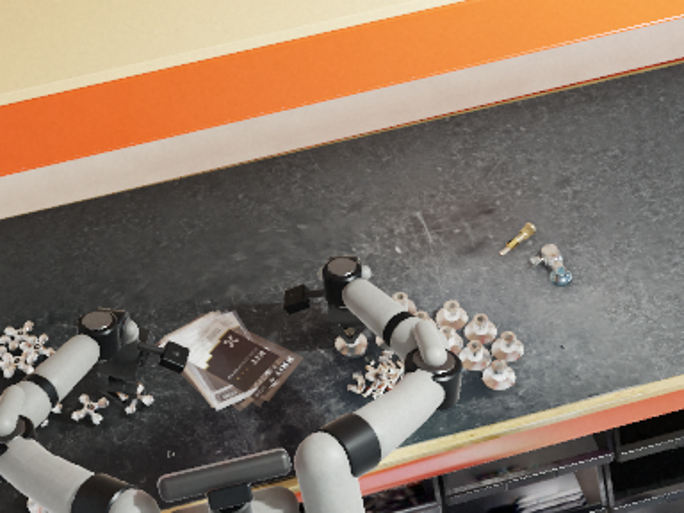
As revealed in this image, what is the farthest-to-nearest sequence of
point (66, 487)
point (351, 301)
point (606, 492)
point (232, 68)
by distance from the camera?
1. point (606, 492)
2. point (351, 301)
3. point (66, 487)
4. point (232, 68)

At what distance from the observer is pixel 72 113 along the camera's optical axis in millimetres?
2227

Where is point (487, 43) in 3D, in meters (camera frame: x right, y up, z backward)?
(0.190, 0.279, -2.344)

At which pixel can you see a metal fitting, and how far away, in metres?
[480,355], 3.078 metres

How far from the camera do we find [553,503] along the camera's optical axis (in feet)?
11.44

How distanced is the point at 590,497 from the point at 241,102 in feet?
4.80

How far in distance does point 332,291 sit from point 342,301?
0.03m

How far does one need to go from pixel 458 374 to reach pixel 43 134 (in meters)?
0.76

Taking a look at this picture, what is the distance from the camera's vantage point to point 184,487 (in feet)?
7.83

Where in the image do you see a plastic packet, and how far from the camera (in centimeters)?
(248, 364), 310.7 centimeters

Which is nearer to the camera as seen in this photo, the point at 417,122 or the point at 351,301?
the point at 351,301

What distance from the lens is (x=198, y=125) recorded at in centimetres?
230.3

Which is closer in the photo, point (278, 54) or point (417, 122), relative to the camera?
point (278, 54)

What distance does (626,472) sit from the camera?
3502mm

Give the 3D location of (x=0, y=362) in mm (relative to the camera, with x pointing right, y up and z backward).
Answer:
(-593, -184, -3124)

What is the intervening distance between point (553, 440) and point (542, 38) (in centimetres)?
94.3

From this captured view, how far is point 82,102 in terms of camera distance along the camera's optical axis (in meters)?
2.22

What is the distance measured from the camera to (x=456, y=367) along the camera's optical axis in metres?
2.66

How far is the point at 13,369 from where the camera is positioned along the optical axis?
3.12m
